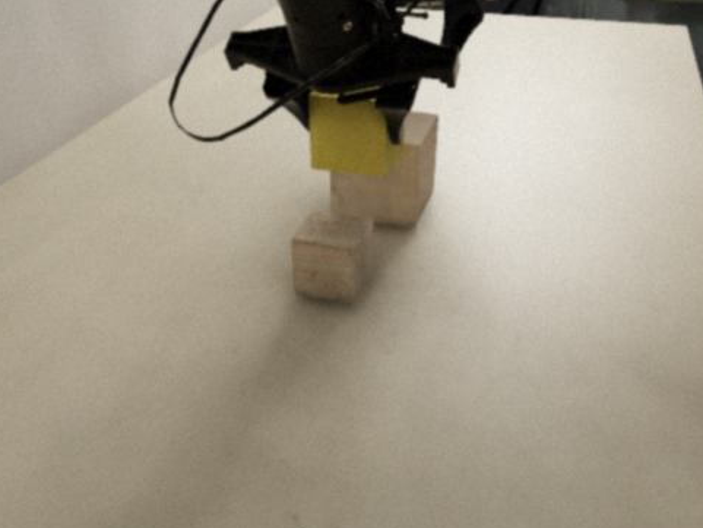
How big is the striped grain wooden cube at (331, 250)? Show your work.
Actual size ≈ 6.9 cm
Endpoints: (325, 299), (337, 213)
Size in the image = √((337 - 325)² + (299 - 213)²) = 87 px
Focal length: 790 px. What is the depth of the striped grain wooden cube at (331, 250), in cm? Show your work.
Distance from the camera = focal length · actual size / size in the image = 790 · 6.9 / 87 = 62.7 cm
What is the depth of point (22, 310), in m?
0.603
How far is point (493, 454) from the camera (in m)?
0.470
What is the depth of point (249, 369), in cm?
54.0
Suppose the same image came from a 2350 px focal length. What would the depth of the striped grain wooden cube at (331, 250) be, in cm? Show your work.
Distance from the camera = focal length · actual size / size in the image = 2350 · 6.9 / 87 = 186.4 cm
